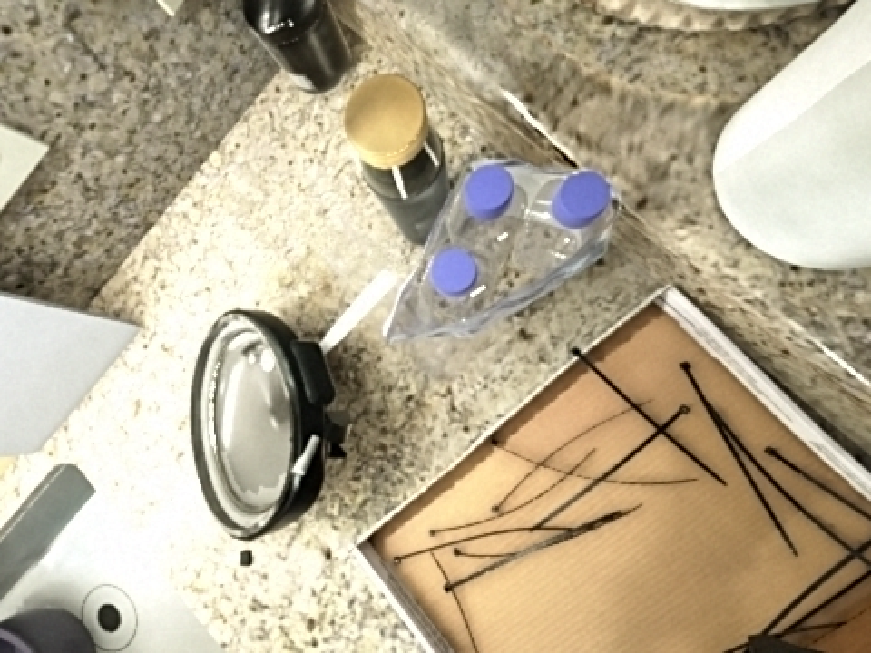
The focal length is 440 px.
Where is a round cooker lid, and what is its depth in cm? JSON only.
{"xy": [238, 448], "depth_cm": 48.6}
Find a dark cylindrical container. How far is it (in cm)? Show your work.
Position in the image: (318, 57)
Edges: (274, 56), (331, 11)
Apparent size = sqrt((331 - 274)^2 + (56 - 11)^2) = 73 px
Physical size: about 7.2 cm
Depth = focal length * physical size / apparent size = 440 * 7.2 / 73 = 43.4 cm
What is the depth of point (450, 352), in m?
0.48
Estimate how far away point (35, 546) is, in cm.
72.7
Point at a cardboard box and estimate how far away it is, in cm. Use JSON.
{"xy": [672, 555], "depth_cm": 42.4}
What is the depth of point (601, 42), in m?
0.34
